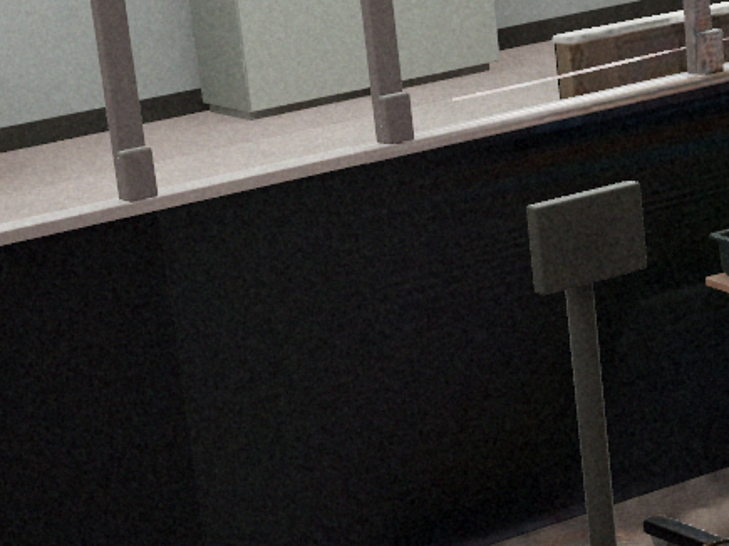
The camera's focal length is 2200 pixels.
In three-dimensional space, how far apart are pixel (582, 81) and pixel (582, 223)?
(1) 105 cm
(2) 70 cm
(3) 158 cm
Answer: 1
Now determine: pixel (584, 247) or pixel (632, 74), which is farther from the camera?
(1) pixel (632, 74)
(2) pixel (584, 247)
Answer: 1
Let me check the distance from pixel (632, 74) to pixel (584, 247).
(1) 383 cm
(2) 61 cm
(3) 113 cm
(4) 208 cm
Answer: 3
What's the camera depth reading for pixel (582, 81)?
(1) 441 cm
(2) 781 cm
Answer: 1
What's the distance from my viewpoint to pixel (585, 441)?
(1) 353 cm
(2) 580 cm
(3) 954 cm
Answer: 1
